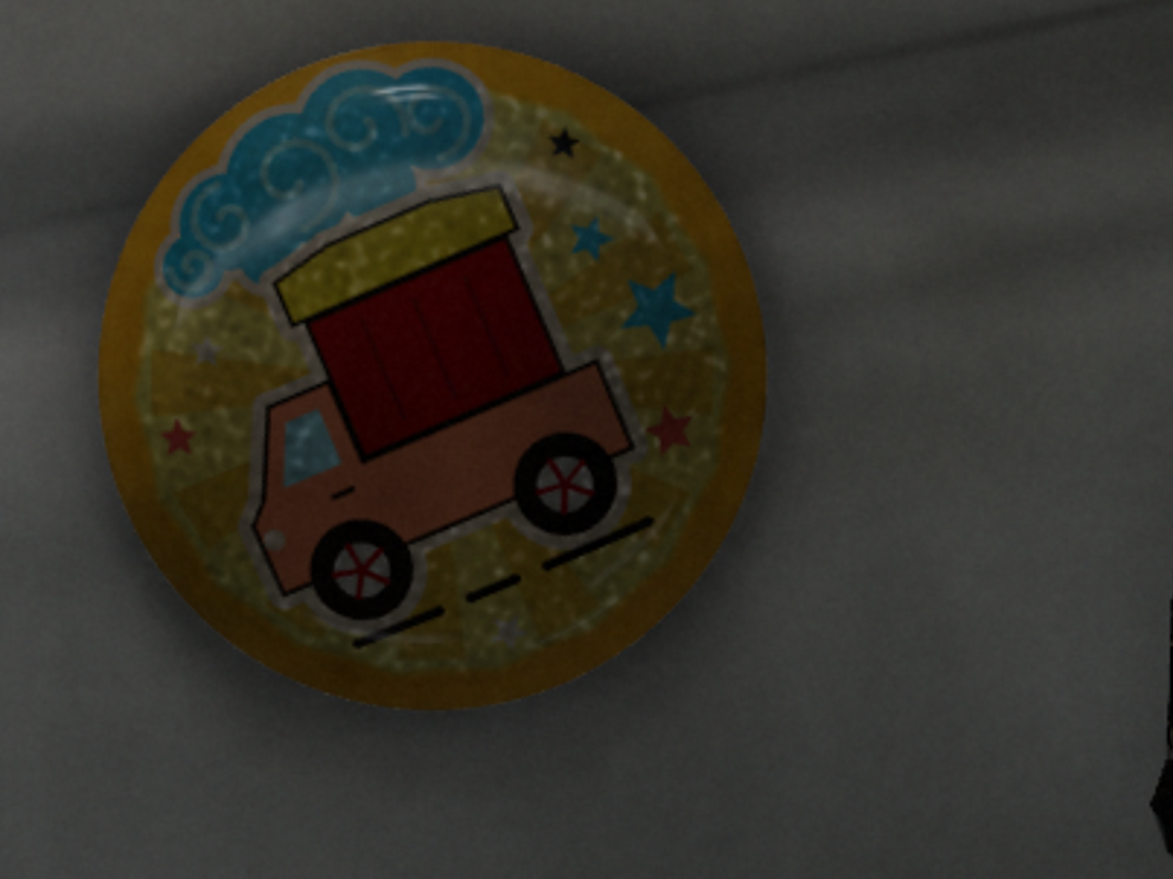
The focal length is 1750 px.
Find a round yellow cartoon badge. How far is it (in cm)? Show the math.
Location: (315, 309)
Endpoints: (195, 613), (669, 139)
Size in the image = sqrt((669 - 195)^2 + (613 - 139)^2) = 670 px
Physical size: about 4.2 cm
Distance = focal length * physical size / size in the image = 1750 * 4.2 / 670 = 11.0 cm
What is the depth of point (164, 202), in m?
0.110
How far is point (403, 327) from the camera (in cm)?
10.8
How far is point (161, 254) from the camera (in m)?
0.110
